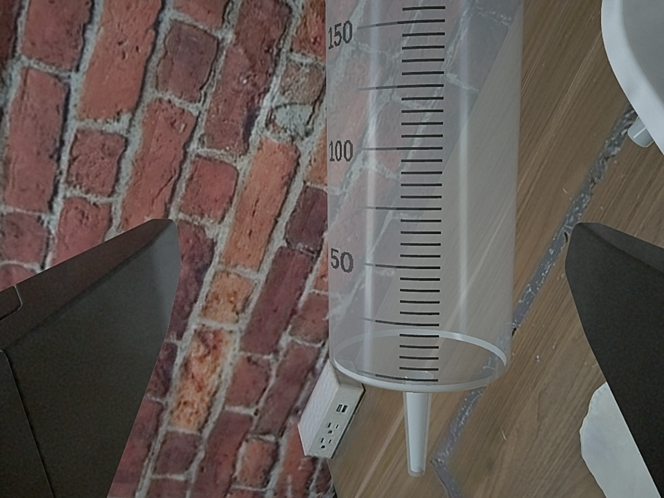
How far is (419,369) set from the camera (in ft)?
0.456

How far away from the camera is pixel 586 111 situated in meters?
0.603

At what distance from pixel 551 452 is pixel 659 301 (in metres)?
0.512

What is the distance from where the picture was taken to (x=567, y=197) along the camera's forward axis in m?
0.599

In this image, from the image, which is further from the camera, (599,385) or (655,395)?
(599,385)

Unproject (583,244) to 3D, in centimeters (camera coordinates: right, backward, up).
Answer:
(4.4, -10.6, 0.1)

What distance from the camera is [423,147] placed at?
131 millimetres

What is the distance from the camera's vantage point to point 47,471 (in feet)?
0.231

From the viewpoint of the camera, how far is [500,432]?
0.606 meters

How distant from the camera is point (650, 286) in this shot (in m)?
0.086

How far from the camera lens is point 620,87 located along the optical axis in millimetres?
569

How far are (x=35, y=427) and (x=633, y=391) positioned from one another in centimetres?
8.3

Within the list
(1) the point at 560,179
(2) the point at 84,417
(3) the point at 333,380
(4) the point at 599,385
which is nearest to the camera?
(2) the point at 84,417

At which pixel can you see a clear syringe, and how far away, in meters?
[388,58], 0.131 meters

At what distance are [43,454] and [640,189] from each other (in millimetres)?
547

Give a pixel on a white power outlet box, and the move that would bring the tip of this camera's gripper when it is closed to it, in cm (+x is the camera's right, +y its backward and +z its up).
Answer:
[321,434], offset (-2.3, -78.8, -27.9)

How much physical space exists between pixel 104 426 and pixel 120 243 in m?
0.028

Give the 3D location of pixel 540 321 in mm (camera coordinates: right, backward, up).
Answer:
(206, -592, -71)
